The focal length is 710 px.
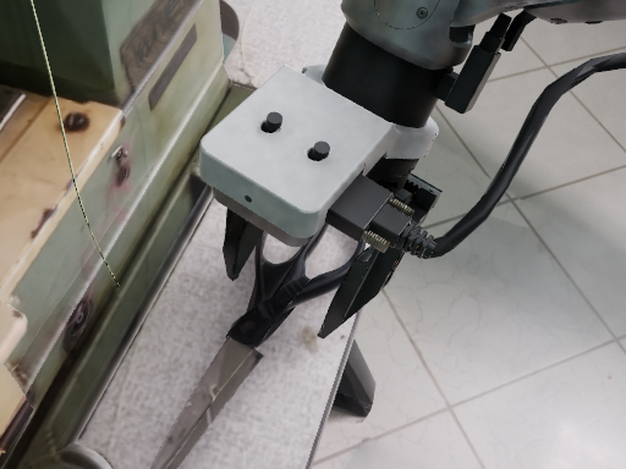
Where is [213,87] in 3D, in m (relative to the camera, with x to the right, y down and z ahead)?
(-0.059, -0.087, 0.418)

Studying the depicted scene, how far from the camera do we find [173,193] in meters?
0.389

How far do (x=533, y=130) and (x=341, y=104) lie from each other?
0.072 m

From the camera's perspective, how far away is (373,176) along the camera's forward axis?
0.291 meters

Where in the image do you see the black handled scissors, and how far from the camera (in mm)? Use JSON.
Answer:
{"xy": [270, 301], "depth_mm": 353}

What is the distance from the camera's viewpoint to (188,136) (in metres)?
0.397

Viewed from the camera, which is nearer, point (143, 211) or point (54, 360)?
point (54, 360)

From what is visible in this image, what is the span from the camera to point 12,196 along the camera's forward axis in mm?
277

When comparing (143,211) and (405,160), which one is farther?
(143,211)

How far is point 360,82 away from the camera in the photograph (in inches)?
11.01

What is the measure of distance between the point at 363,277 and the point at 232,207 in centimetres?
8.2

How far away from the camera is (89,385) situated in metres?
0.317

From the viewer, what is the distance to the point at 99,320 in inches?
13.29

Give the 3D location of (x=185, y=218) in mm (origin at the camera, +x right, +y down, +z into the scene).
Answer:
(-69, -9, 380)

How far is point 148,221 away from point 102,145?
0.077 meters

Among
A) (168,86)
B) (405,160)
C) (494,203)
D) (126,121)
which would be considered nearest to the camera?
(494,203)

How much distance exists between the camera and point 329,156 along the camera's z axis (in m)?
0.244

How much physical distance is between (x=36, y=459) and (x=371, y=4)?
0.228m
